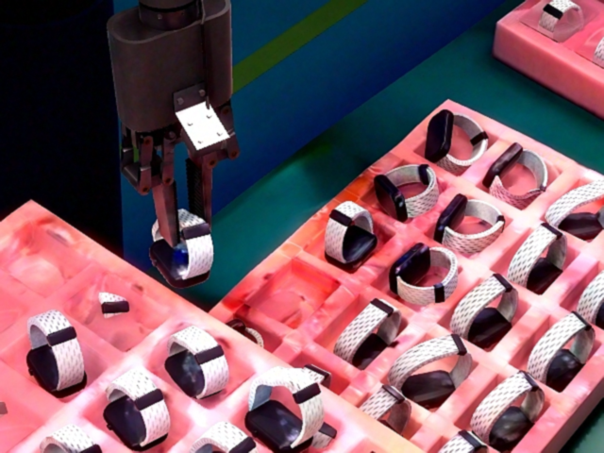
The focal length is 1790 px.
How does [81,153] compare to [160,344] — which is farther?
[81,153]

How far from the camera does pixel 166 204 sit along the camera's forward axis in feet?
4.463

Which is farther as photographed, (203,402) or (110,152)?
(110,152)

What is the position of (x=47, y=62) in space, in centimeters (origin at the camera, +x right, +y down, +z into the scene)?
(-27.2, -17.5, 191.6)

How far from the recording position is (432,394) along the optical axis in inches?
62.04

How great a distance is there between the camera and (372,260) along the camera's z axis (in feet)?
5.486

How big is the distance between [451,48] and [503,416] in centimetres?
54.9

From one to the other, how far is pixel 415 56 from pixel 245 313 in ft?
5.221

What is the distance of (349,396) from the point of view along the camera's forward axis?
1.552 metres

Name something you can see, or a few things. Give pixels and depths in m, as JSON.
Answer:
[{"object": "watch", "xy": [197, 242], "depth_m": 1.383}]

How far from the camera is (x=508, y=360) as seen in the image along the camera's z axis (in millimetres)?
1592

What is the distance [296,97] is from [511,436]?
157.1 centimetres

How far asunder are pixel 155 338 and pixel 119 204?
0.763 metres

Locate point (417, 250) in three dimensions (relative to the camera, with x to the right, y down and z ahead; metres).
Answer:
(0.107, 0.022, 1.658)

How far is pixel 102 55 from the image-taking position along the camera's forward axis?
6.448 ft

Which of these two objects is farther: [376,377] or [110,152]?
[110,152]

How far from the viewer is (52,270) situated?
1.488 m

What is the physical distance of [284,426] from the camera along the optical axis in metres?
1.364
